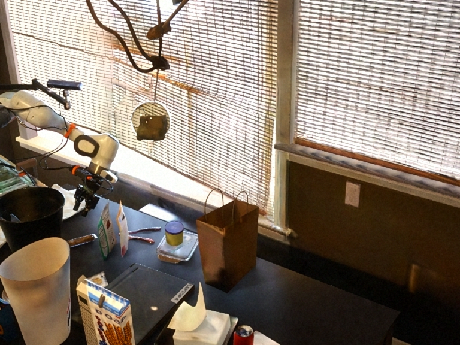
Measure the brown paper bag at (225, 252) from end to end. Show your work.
True size ≈ 34.1 cm
Opposite edges: (223, 291), (228, 203)
Size in pixels = sqrt((228 - 223)^2 + (291 - 203)^2) = 88 px
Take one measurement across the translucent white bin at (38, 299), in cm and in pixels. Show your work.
True size ≈ 21.2 cm
Opposite edges: (5, 291), (69, 290)
Size in pixels = sqrt((69 - 5)^2 + (291 - 290)^2) = 64 px
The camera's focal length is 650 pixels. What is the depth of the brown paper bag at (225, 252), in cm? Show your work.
Distance from the camera = focal length * true size / size in pixels = 650 * 34.1 / 88 = 251.9 cm
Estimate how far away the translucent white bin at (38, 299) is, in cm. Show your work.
Distance from the camera = focal length * true size / size in pixels = 650 * 21.2 / 64 = 215.3 cm
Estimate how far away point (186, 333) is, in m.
2.154
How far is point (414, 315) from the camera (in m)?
3.011
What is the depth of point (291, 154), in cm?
302.8
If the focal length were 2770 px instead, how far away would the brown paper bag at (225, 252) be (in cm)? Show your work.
Distance from the camera = focal length * true size / size in pixels = 2770 * 34.1 / 88 = 1073.4 cm
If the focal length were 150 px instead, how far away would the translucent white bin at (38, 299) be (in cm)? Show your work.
Distance from the camera = focal length * true size / size in pixels = 150 * 21.2 / 64 = 49.7 cm
